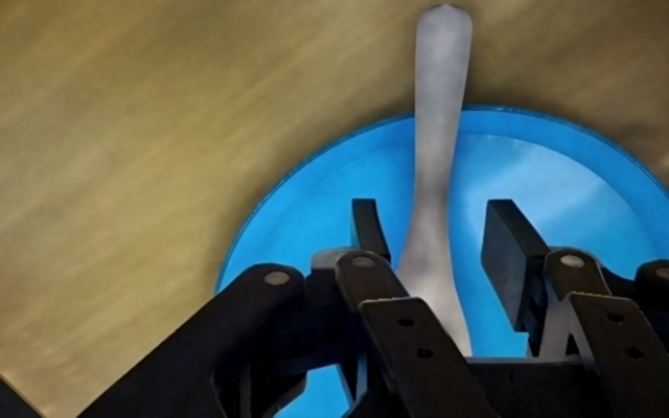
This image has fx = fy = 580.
**Quick check: fingertips to the silver spoon seen at (432, 115), along the approach axis, how far?**
1.6 centimeters

**Quick check: fingertips to the surface at (378, 208), along the approach axis, how far?**
2.8 centimeters

**Quick check: fingertips to the surface at (584, 195), along the approach axis, how far?
A. 2.6 centimeters B. 1.3 centimeters**
A

**Quick check: fingertips to the surface at (481, 227), along the approach axis, how far?**
2.7 centimeters

**Left or right of the claw is the surface at (378, 208)?
A. left B. right**
A

**On which side, left or right, of the fingers is the surface at (481, 227)?
A. left B. right**
B

**to point at the silver spoon seen at (432, 115) how must the gripper move in left right and up down
A. 0.2 centimeters right, then 2.9 centimeters up B. 0.2 centimeters right, then 2.9 centimeters down**
A

**In the eye-in-hand camera, how far vertically is the surface at (481, 227) from the gripper's approach line?**
1.3 centimeters down

